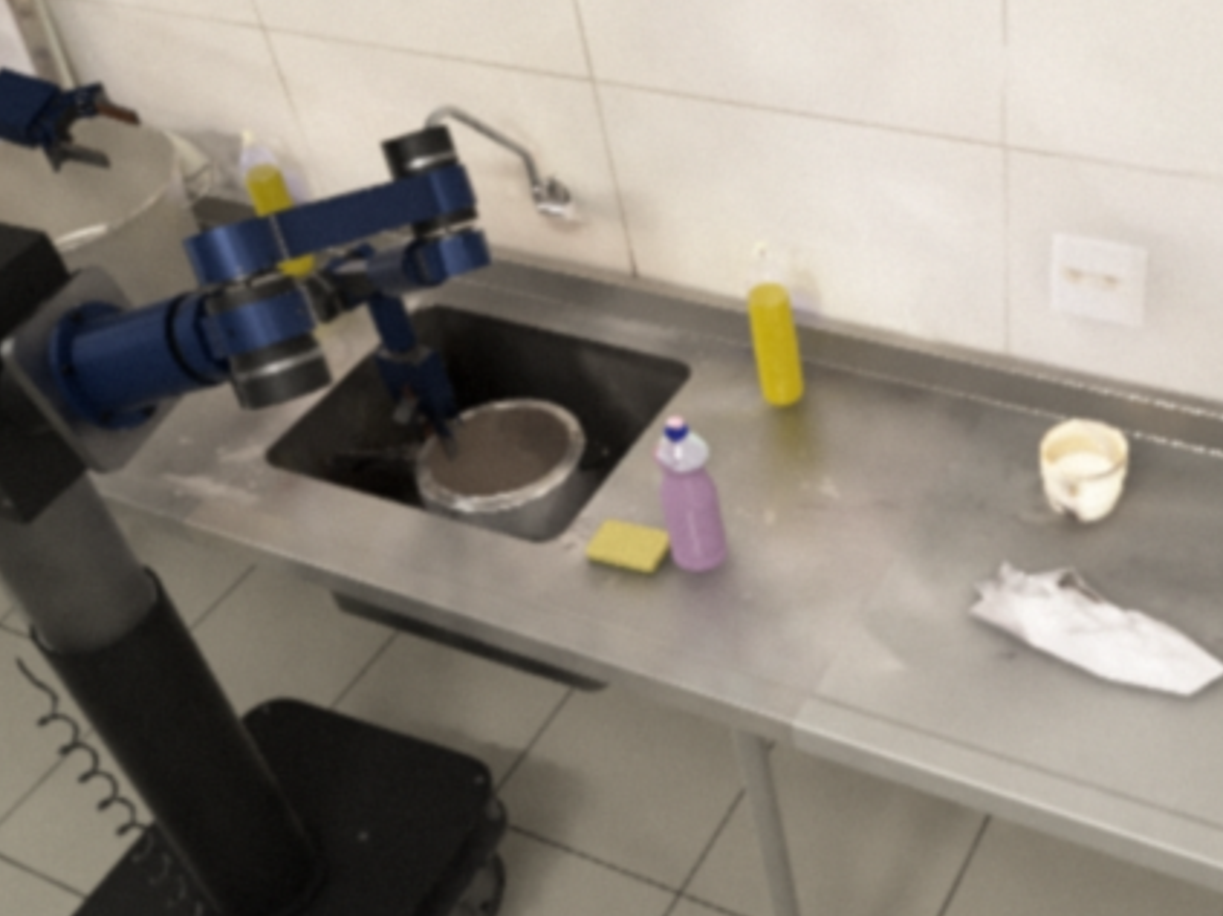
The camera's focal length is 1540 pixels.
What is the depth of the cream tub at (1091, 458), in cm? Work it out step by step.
Actual span: about 12.6 cm
Edge pixels: (1084, 419), (1084, 519)
Span in the image = 519 - 419 = 100 px
Depth = focal length * actual span / span in the image = 1540 * 12.6 / 100 = 194.0 cm
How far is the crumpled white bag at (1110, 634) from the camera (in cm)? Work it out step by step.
Actual span: about 27.9 cm
Edge pixels: (995, 579), (1209, 681)
Span in the image = sqrt((1209 - 995)^2 + (681 - 579)^2) = 237 px
Depth = focal length * actual span / span in the image = 1540 * 27.9 / 237 = 181.3 cm
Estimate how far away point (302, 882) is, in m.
2.24
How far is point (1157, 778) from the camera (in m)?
1.62
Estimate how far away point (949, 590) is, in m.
1.84
